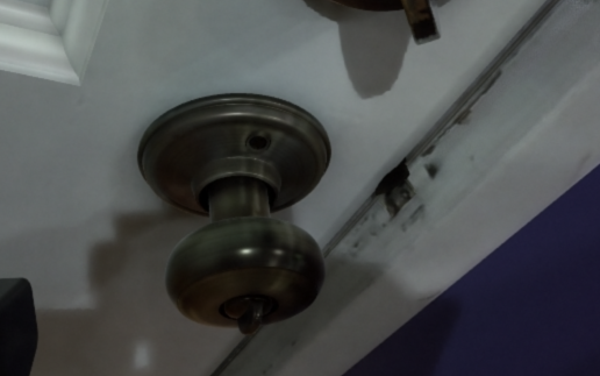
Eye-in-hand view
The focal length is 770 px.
The camera sees the surface at (501,41) at a depth of 24.3 centimetres.
Seen from the camera, the surface at (470,57) lies at a depth of 24.8 centimetres.
From the surface at (372,240) to the surface at (501,41) it is 10.9 centimetres.
Relative to the camera, the surface at (372,240) sits at a depth of 32.2 centimetres.
In camera coordinates, the surface at (159,70) has a depth of 24.1 centimetres.
